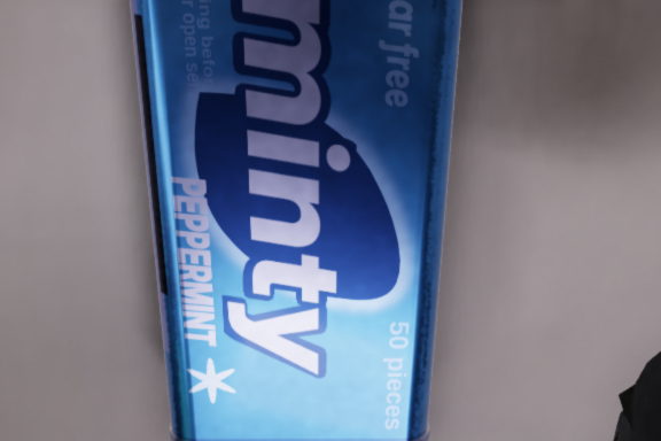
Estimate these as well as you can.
> What forward advance puts the fingertips level with the blue box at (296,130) in millimeters?
27 mm
> How much left-right adjustment before the fingers are lined up with the surface at (582,108) in millimeters?
Right 39 mm
> Left/right offset of the surface at (131,396) with respect to the end effector in millimeters?
Left 28 mm
> Determine whether the surface at (352,13) is within 100 mm of the end-effector fingertips.
Yes
> I need the approach-axis distance from the fingertips to the surface at (131,396). Give it in millimeters.
30 mm
